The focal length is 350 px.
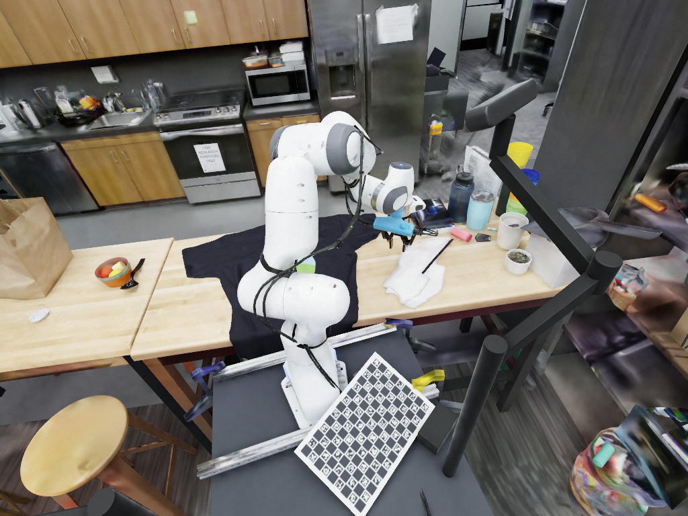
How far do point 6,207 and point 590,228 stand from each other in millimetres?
2120

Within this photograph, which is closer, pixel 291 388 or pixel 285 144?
pixel 285 144

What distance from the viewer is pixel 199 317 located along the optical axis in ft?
3.981

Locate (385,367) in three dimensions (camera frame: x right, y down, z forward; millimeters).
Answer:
(106, 281, 890)

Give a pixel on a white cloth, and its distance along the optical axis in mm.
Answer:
(414, 265), 1315 mm

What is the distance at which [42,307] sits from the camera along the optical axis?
1311mm

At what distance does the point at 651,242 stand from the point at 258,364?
175.3 cm

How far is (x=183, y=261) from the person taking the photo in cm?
144.9

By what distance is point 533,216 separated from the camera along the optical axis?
1.644 ft

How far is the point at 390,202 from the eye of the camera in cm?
104.5

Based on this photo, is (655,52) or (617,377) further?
(617,377)

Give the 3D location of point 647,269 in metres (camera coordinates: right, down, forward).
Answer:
(1.332, 0.049, 1.517)

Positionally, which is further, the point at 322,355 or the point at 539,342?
the point at 539,342

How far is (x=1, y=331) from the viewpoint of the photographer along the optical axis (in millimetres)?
1235

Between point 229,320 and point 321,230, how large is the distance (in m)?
0.561

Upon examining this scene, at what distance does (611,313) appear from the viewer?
1.801 metres

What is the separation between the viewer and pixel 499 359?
0.463 m

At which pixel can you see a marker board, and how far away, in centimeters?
(379, 430), 82.1 centimeters

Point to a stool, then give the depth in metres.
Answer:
(89, 428), 1.264 metres

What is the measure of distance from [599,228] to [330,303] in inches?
35.54
